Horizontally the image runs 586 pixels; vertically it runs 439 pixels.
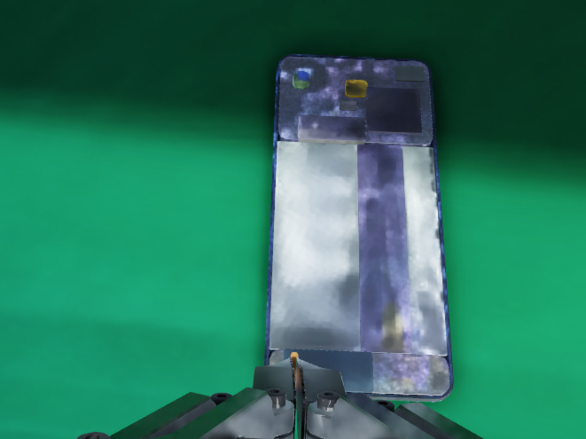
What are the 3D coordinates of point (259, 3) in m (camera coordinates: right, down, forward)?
(-0.017, -0.112, 0.342)

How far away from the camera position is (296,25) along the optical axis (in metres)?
0.34

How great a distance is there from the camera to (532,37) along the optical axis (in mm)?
340

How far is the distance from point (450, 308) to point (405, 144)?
0.08m

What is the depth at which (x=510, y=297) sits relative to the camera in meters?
0.28

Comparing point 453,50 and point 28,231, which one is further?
point 453,50

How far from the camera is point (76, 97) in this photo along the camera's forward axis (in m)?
0.32

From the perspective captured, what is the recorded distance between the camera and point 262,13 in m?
0.34

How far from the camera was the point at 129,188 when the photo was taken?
297mm

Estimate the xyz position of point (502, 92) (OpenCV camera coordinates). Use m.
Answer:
(0.102, -0.062, 0.326)

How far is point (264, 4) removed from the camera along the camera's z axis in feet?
1.12

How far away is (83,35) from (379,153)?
0.521 ft

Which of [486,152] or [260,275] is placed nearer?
[260,275]

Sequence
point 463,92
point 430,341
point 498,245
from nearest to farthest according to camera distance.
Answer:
1. point 430,341
2. point 498,245
3. point 463,92

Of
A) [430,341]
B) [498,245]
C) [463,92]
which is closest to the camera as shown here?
[430,341]

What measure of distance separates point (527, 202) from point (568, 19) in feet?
0.37

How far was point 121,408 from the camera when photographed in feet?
0.85

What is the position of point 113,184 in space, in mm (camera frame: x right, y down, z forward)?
(-81, -16, 297)

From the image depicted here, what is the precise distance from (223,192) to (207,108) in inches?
1.78

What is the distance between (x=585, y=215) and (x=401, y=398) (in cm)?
12.2

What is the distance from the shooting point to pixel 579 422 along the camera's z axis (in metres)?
0.27

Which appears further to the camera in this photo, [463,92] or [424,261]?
[463,92]

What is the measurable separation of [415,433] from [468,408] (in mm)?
144
